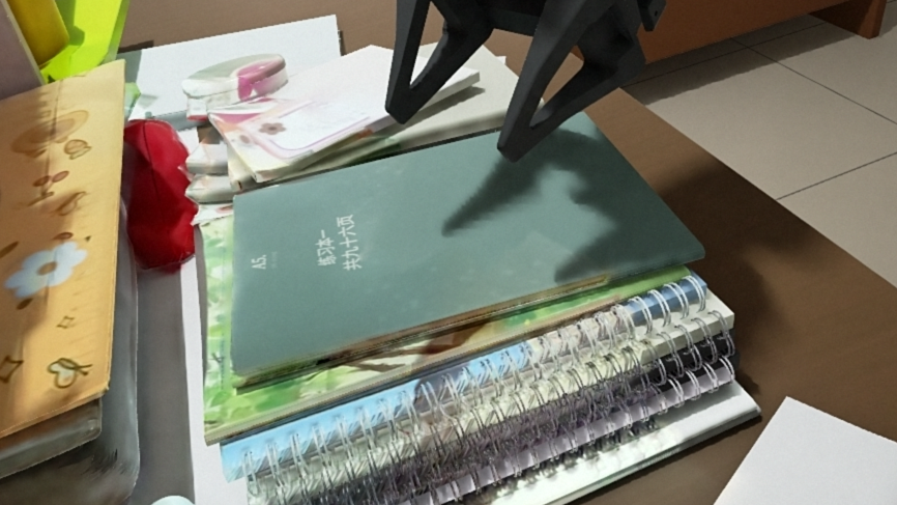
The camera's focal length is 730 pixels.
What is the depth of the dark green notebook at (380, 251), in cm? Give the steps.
Physical span ≈ 20.8 cm
Endpoints: (232, 292), (644, 179)
Apparent span = √((644 - 232)² + (292 - 179)²) = 427 px
Depth = focal length · physical span / apparent span = 730 · 20.8 / 427 = 35.6 cm
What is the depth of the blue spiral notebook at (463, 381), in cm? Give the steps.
Physical span ≈ 21.1 cm
Endpoints: (223, 474), (706, 288)
Apparent span = √((706 - 223)² + (474 - 288)²) = 518 px
Depth = focal length · physical span / apparent span = 730 · 21.1 / 518 = 29.7 cm
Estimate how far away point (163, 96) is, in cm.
60.6
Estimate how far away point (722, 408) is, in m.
0.31
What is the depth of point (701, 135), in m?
1.78
